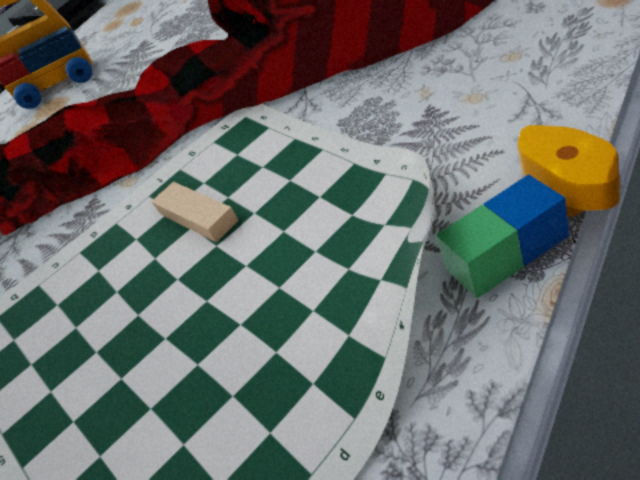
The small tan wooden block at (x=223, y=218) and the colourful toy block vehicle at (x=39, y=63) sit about 0.398 metres from each other.
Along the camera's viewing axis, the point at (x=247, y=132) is 0.570 metres out.
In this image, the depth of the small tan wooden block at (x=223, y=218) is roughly 0.478 metres.
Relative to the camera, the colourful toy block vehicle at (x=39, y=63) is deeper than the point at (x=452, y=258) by 0.367 metres.
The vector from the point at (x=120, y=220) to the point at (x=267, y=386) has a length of 0.235 metres.
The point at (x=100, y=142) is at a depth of 0.580 metres.
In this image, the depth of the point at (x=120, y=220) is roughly 0.541 metres.
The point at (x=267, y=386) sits 0.377 metres from the camera.
